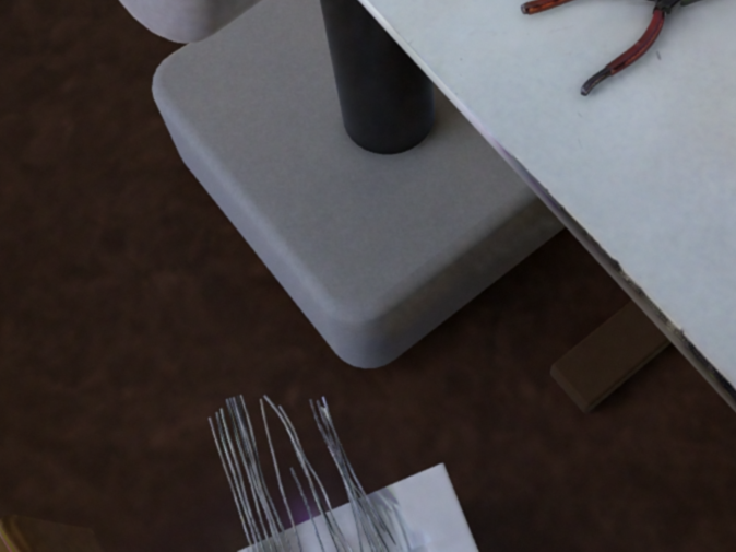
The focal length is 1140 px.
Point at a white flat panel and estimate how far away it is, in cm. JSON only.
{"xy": [422, 520], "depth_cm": 138.4}
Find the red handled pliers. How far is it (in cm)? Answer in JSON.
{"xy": [664, 0], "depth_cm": 107.1}
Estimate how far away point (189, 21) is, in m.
0.621
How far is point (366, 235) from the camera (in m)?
1.513
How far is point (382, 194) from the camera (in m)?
1.543
